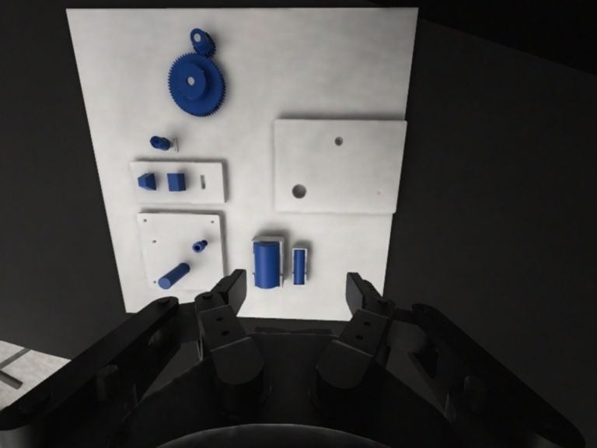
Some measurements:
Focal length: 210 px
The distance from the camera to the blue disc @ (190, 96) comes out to 229 millimeters.
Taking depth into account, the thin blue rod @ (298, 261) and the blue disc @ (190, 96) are 228 millimeters apart.
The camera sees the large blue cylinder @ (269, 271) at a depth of 262 millimeters.
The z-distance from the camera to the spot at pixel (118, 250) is 297 millimeters.
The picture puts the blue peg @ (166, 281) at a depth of 250 millimeters.
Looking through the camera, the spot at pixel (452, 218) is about 278 millimeters away.
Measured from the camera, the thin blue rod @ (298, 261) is 276 millimeters away.
